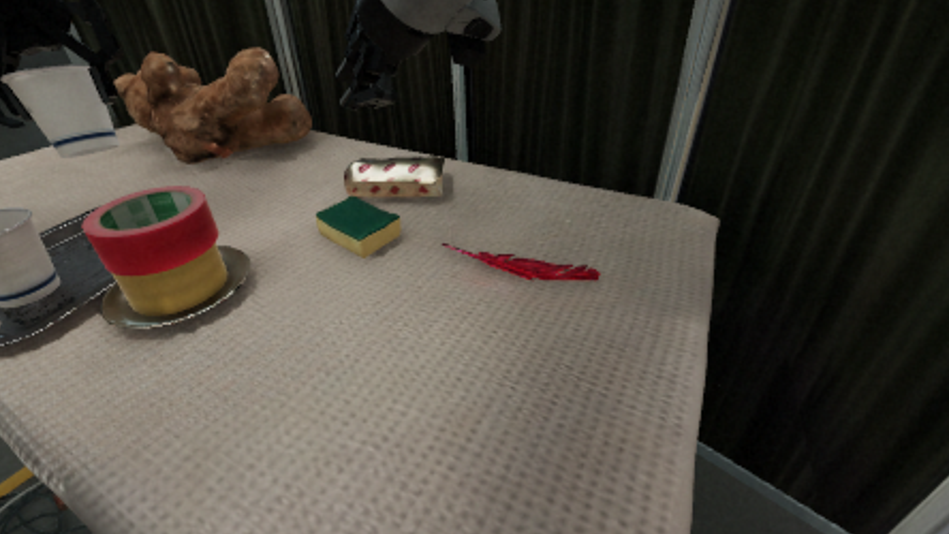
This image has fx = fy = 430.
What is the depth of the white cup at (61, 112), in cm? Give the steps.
Real size ≈ 10.0 cm
Edge pixels: (42, 68), (81, 155)
Apparent size = sqrt((81 - 42)^2 + (155 - 68)^2) = 95 px
Distance from the camera = focal length * real size / apparent size = 430 * 10.0 / 95 = 45.3 cm
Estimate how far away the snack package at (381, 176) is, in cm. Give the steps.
Real size ≈ 14.6 cm
Edge pixels: (344, 176), (441, 176)
Apparent size = 441 - 344 = 97 px
Distance from the camera = focal length * real size / apparent size = 430 * 14.6 / 97 = 64.7 cm
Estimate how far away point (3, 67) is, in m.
0.435
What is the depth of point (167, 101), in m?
0.732
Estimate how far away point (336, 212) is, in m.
0.555
